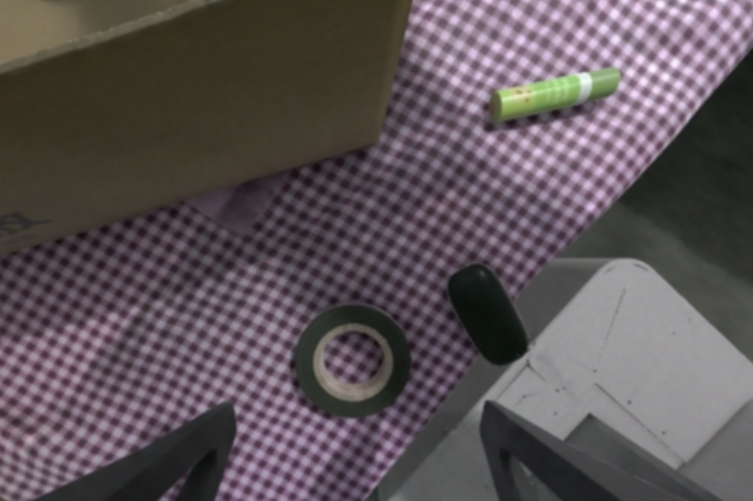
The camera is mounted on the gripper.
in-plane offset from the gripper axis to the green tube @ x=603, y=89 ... right by 12 centimetres, up by 12 centimetres
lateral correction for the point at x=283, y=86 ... left by 2 centimetres
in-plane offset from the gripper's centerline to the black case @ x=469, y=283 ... right by 6 centimetres, up by 3 centimetres
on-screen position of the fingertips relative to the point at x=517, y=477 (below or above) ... above
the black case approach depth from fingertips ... 7 centimetres
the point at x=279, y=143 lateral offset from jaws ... left by 3 centimetres
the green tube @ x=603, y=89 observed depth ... 15 centimetres
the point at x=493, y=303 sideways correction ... right by 7 centimetres
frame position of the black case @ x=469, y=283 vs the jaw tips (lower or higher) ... higher
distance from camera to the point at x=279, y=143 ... 13 centimetres
